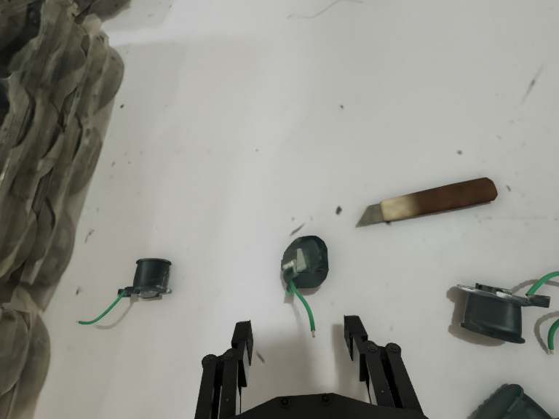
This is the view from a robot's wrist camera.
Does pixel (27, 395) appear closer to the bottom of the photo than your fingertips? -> Yes.
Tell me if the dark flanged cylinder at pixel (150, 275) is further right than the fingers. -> No
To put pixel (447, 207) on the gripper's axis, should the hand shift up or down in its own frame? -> For pointing at pixel (447, 207), the required vertical shift in the end effector's frame is up.
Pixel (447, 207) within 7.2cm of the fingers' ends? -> No
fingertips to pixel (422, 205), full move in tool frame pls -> Go 9.4cm to the right, 6.4cm up and 5.1cm forward.
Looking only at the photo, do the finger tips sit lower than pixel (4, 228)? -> Yes.
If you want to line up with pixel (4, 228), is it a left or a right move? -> That's left.
